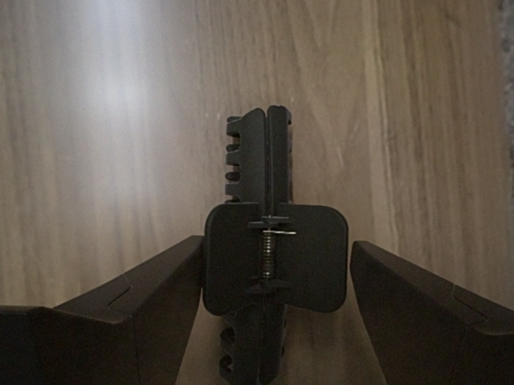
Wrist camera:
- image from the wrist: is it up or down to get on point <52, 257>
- down
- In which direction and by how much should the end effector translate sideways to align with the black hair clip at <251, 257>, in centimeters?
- left 0.8cm
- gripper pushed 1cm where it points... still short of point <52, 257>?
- yes
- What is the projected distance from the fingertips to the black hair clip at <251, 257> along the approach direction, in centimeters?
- 0.6cm
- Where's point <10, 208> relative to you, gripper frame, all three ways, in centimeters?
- left 10.8cm, up 0.1cm, forward 3.7cm
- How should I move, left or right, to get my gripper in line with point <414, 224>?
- right
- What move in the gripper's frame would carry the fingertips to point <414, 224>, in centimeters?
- right 6.9cm, down 1.6cm, forward 5.8cm
